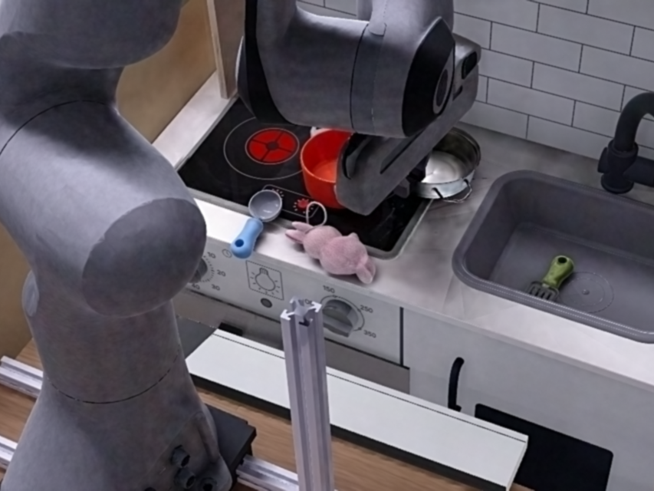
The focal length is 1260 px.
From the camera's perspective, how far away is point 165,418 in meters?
1.001

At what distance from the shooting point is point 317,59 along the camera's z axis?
41.46 inches

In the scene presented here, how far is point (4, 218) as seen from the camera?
823 millimetres

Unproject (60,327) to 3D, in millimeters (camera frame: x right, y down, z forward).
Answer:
(-190, 59, 891)

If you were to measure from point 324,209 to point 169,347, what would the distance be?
0.369 meters

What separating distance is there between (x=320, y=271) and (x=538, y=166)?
0.274 metres

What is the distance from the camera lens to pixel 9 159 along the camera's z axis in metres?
0.811

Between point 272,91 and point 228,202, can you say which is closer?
point 272,91

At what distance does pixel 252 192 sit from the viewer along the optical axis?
133.9 cm

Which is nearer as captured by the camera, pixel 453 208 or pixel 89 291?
pixel 89 291

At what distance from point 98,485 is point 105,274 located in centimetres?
27.2

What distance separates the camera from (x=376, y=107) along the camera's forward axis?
1050 mm

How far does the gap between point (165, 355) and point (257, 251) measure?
1.083 ft

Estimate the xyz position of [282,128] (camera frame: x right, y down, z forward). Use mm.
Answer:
(-50, -131, 1407)

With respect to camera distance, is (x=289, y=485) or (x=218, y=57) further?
(x=218, y=57)

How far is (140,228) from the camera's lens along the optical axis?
767 mm

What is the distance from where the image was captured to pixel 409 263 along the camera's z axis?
126.4 cm
